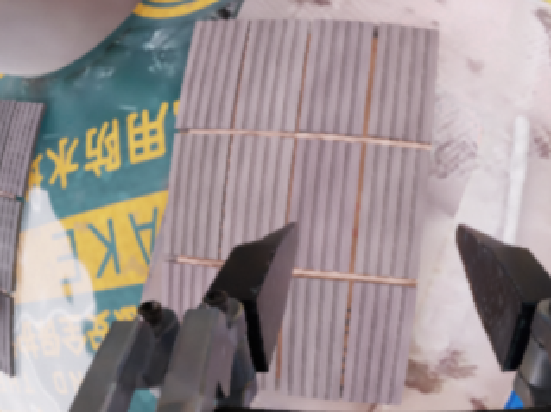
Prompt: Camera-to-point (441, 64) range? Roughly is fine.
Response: 11 inches

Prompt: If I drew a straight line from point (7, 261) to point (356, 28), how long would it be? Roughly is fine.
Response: 16 inches

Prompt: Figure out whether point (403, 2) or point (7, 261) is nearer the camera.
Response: point (403, 2)

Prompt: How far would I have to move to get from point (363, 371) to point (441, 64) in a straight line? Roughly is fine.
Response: 10 inches

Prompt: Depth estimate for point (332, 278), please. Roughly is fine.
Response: 11 inches

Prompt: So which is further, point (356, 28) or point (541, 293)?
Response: point (356, 28)

